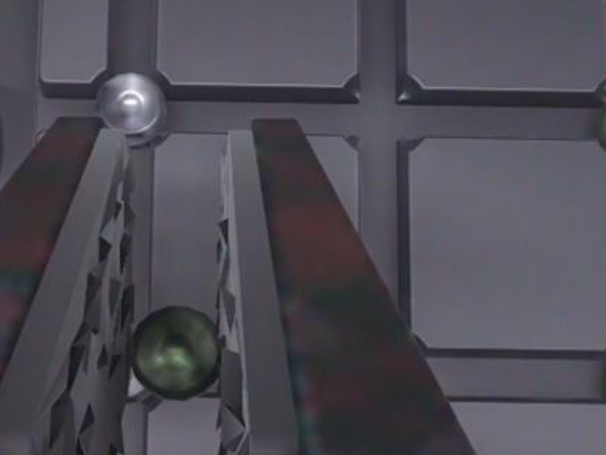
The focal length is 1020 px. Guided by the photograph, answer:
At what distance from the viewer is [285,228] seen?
0.206 ft

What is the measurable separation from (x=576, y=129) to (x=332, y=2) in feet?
0.114

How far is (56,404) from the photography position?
0.047 m

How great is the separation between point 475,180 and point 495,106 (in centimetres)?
1.2

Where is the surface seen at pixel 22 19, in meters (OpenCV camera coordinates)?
(-0.040, -0.029, 0.144)

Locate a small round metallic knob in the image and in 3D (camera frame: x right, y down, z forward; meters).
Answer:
(178, 355), at (-0.011, 0.012, 0.091)

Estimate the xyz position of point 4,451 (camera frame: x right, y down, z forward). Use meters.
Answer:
(-0.012, 0.009, 0.040)

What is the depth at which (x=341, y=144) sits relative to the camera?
0.126 meters

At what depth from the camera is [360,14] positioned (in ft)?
0.433

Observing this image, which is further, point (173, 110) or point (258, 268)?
point (173, 110)

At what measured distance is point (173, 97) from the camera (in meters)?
0.129

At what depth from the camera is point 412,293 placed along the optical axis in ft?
0.405

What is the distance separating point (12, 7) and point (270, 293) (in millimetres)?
103

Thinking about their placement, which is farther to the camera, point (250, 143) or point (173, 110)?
point (173, 110)

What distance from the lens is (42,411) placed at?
0.043 metres

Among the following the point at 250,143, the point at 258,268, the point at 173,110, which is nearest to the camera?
the point at 258,268

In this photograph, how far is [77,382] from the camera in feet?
0.170
